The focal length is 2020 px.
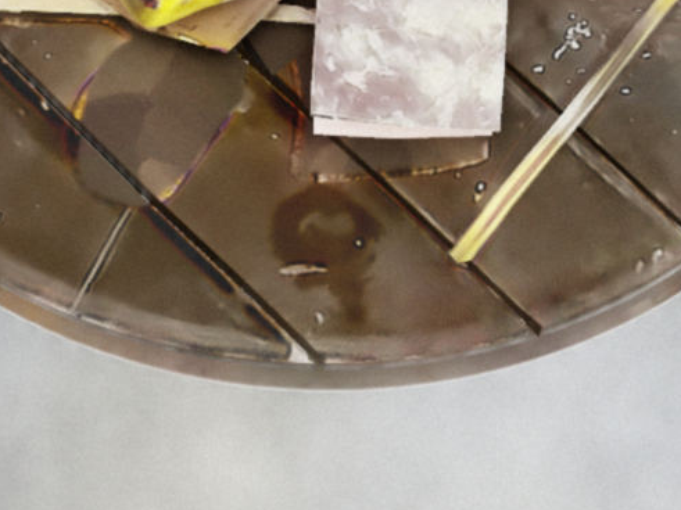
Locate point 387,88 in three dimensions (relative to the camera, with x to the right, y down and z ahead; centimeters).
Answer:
(2.7, -9.5, 114.6)

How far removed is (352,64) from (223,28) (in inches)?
3.24

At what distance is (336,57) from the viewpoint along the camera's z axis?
1.149m

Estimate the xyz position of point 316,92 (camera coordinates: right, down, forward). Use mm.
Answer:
(-13, -92, 1137)

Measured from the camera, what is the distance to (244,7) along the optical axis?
1.179 metres

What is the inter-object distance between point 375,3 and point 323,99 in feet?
0.247

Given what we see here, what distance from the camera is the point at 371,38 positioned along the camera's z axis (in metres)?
1.160

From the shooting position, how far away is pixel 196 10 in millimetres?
1174

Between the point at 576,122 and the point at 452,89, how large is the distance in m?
0.077

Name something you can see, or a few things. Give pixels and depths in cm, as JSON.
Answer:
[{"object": "folded purple sandpaper", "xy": [408, 58], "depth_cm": 115.8}, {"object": "yellow strip", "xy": [526, 172], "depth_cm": 116.2}, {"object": "wooden stick", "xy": [89, 4], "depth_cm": 118.2}]

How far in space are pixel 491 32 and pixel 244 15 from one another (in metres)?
0.144

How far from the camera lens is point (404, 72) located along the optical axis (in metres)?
1.153

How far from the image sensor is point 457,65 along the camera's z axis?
116.4cm

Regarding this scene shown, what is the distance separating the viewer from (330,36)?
1.156 meters

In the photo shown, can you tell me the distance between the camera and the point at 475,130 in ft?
3.761
